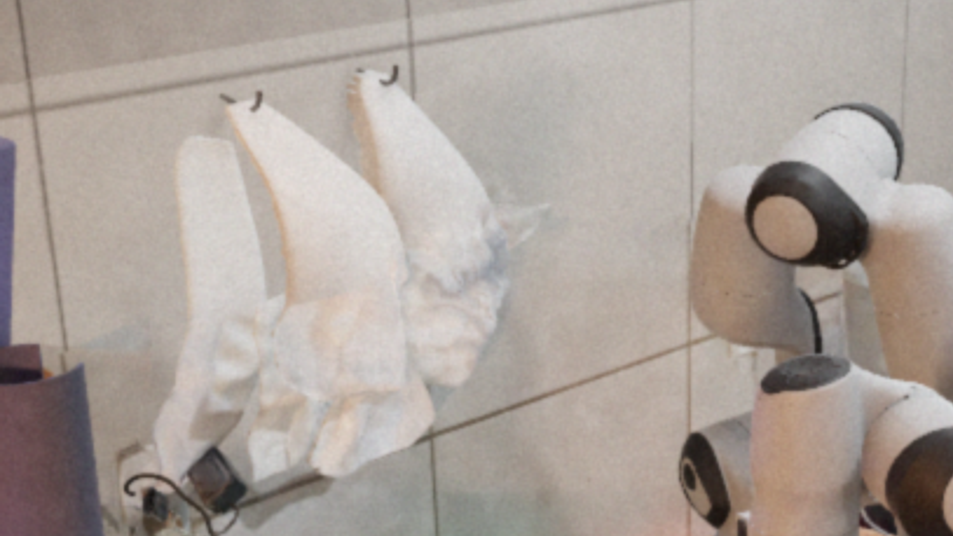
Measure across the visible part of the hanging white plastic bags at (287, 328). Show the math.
Real span: about 37.1 cm
Edge pixels: (275, 110), (295, 463)
Apparent span = sqrt((295 - 275)^2 + (463 - 110)^2) = 354 px
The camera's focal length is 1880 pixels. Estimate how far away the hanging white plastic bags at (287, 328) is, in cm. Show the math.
Distance = focal length * real span / apparent span = 1880 * 37.1 / 354 = 197.0 cm
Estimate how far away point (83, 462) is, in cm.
122.7
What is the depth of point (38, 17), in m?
1.766
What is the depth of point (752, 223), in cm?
181.0
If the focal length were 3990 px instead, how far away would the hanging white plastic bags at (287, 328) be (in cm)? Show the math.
Distance = focal length * real span / apparent span = 3990 * 37.1 / 354 = 418.2 cm
